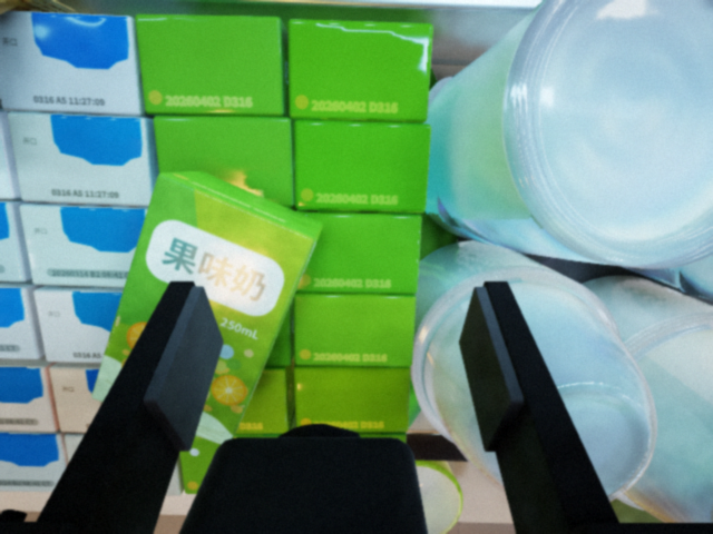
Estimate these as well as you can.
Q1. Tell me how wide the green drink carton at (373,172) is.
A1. roughly 4.1 cm

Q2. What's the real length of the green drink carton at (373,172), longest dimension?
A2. roughly 6.5 cm

